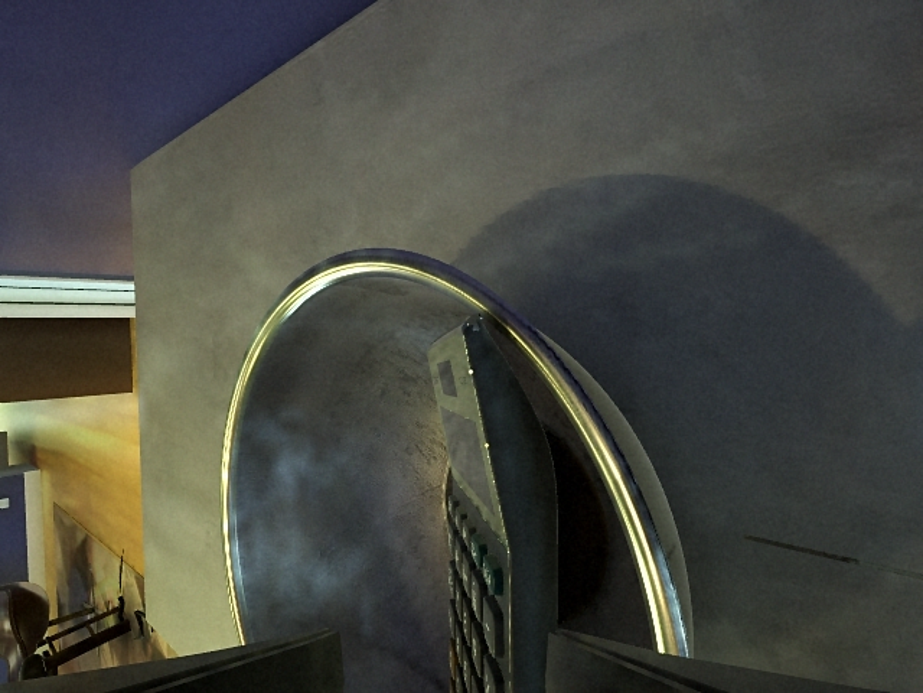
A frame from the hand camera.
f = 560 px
Question: teleop check: sideways distance from claw to the grey calculator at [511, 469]? Reply in plain English.
Answer: It comes to 0.5 inches right.

Question: tool tip to the point at [642, 441], distance please
Reply in plain English.
Answer: 4.5 inches in a straight line.

Question: How far past the fingertips, in the pointing direction, is the point at [665, 640]? Reply in plain English.
Answer: I'd say 0.4 inches.

Question: What lateral offset separates the point at [372, 689] from the gripper's fingertips? Reply in plain English.
Answer: My estimate is 1.3 inches left.

Question: In the gripper's frame of reference, is the grey calculator up or down from the jaws' axis, and how much? Reply in plain English.
Answer: I'd say 0.5 inches up.

Question: Does the end effector need a leftward or rightward shift to align with the point at [665, 640]? Reply in plain English.
Answer: Hmm, right.

Question: If we only count the gripper's forward direction, how far is the grey calculator from the fingertips? Reply in plain English.
Answer: Close to 1.4 inches.

